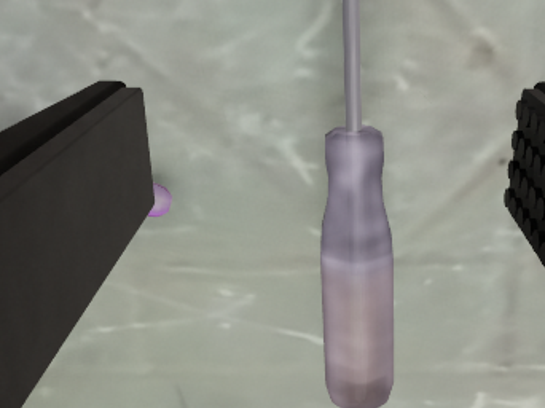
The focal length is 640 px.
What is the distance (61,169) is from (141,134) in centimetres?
3.1

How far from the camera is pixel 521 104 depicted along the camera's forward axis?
0.315 feet

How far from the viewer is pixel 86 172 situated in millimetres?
80

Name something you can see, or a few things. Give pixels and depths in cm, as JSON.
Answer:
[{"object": "translucent purplish handled screwdriver", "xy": [356, 212], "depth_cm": 14.7}]

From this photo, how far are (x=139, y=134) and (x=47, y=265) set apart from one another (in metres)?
0.037

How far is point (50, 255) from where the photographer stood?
7.0 centimetres

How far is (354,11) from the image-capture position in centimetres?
13.6

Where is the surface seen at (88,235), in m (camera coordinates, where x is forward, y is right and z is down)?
(0.081, -0.023, 0.004)

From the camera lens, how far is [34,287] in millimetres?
66

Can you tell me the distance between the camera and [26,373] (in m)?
0.064

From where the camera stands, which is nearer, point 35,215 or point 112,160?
point 35,215

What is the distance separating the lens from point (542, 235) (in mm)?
87

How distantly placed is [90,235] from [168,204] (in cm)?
7.8

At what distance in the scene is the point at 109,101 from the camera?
9.5 cm

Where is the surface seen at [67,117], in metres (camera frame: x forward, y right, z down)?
(0.084, -0.026, -0.011)

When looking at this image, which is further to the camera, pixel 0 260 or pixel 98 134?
pixel 98 134
